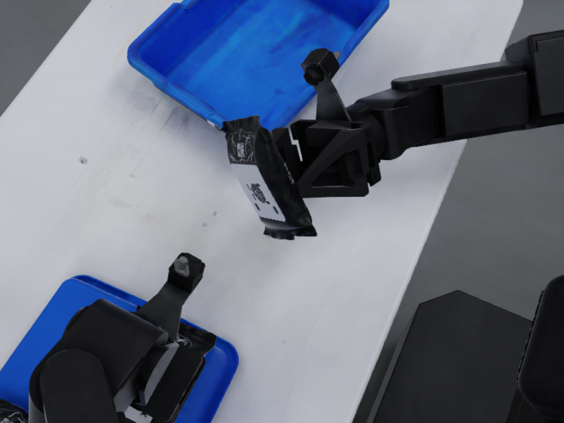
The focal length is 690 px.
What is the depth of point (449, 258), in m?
1.702
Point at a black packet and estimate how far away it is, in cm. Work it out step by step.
Pixel: (264, 164)
Edges: (237, 118), (294, 239)
Span in pixels = sqrt((294 - 237)^2 + (239 - 118)^2) = 134 px
Real span ≈ 12.9 cm
Depth = focal length * real span / span in pixels = 690 * 12.9 / 134 = 66.4 cm
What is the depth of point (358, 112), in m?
0.725
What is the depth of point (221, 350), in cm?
80.5
